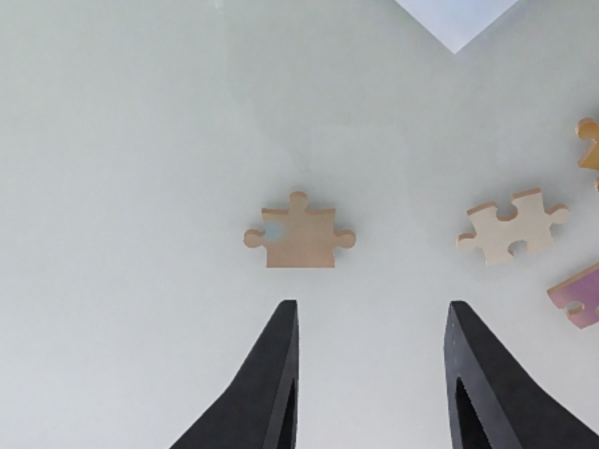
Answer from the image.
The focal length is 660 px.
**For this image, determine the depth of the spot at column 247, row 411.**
9.3 centimetres.

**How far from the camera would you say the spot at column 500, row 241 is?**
15.7 centimetres.

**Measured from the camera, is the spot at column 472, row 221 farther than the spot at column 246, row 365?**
Yes.

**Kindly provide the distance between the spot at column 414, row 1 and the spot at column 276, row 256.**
6.9 centimetres.

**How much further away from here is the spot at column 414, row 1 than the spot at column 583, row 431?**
3.7 centimetres.

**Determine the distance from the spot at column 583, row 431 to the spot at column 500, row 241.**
7.6 centimetres.

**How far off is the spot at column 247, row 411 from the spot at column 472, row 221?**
8.2 centimetres.

